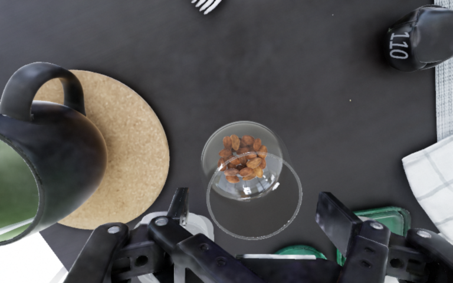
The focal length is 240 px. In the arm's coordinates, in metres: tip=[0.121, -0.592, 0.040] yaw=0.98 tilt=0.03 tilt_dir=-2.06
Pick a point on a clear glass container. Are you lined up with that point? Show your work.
Clear glass container: at (281, 182)
Where the gripper would land: (239, 154)
Gap right in the image: about 0.043 m
Gap up in the image: about -0.021 m
Image right, in the arm's axes = (cos(yaw), sin(yaw)) = (cos(0.98), sin(0.98)) = (0.557, 0.830)
Image up, in the arm's axes = (-sin(yaw), cos(yaw)) = (-0.830, 0.557)
Move = gap right * image right + gap up * image up = 0.043 * (0.557, 0.830) + (-0.021) * (-0.830, 0.557) = (0.041, 0.024) m
Target = tip + move = (0.121, -0.592) + (0.041, 0.024) = (0.162, -0.568) m
Length of the move = sqrt(0.041^2 + 0.024^2) = 0.048 m
Lined up (within 0.02 m)? 0.048 >= 0.02, so no
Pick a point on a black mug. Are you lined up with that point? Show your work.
Black mug: at (48, 153)
Where the gripper would land: (239, 154)
Gap right in the image: about -0.141 m
Gap up in the image: about 0.022 m
Image right, in the arm's axes = (cos(yaw), sin(yaw)) = (cos(0.98), sin(0.98)) = (0.557, 0.830)
Image up, in the arm's axes = (-sin(yaw), cos(yaw)) = (-0.830, 0.557)
Move = gap right * image right + gap up * image up = -0.141 * (0.557, 0.830) + 0.022 * (-0.830, 0.557) = (-0.097, -0.105) m
Target = tip + move = (0.121, -0.592) + (-0.097, -0.105) = (0.024, -0.697) m
Length of the move = sqrt((-0.097)^2 + (-0.105)^2) = 0.143 m
Lined up (within 0.02 m)? 0.143 >= 0.02, so no
